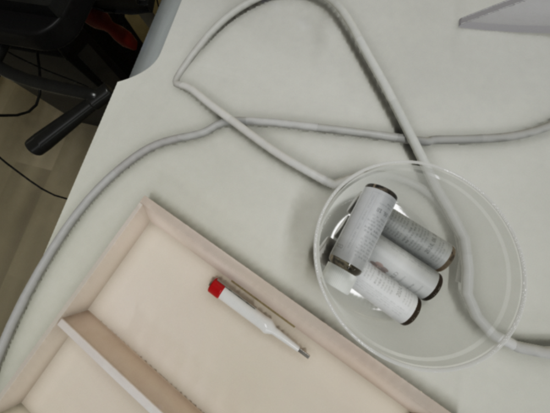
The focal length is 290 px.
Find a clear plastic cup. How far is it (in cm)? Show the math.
Pixel: (467, 323)
Endpoints: (351, 335), (489, 197)
Span in the image = sqrt((489 - 351)^2 + (335 - 197)^2) = 195 px
Physical span ≈ 11.5 cm
Depth = focal length * physical span / span in the image = 290 * 11.5 / 195 = 17.1 cm
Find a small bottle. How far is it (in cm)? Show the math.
Pixel: (415, 238)
Endpoints: (410, 253), (426, 229)
Span in the image = sqrt((426 - 410)^2 + (253 - 229)^2) = 29 px
Physical span ≈ 2.2 cm
Depth = focal length * physical span / span in the image = 290 * 2.2 / 29 = 22.0 cm
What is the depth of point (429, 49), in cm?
27.8
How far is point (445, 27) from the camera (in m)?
0.28
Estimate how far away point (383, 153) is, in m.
0.26
